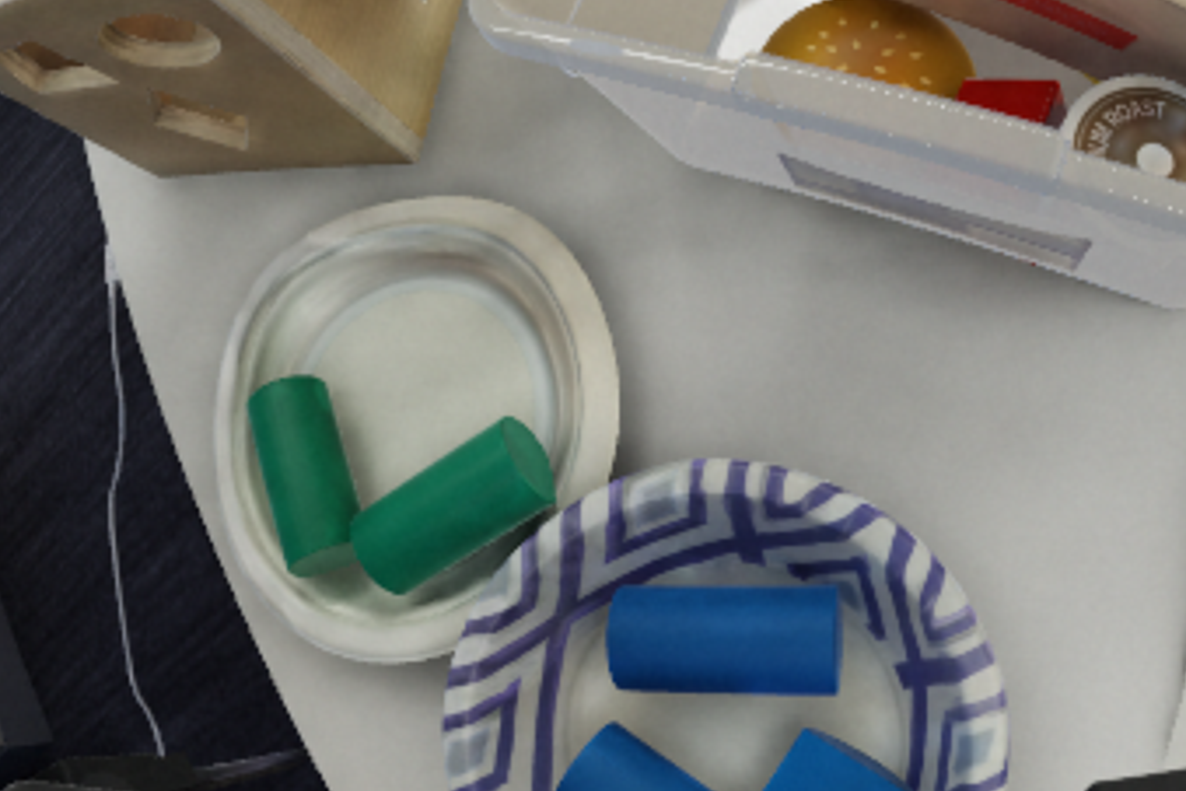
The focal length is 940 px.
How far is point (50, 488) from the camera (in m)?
1.260
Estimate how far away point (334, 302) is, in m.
0.305
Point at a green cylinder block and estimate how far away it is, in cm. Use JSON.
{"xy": [302, 418], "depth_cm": 28.0}
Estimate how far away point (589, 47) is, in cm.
17.3
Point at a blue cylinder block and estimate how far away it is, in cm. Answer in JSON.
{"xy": [757, 624], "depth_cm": 23.8}
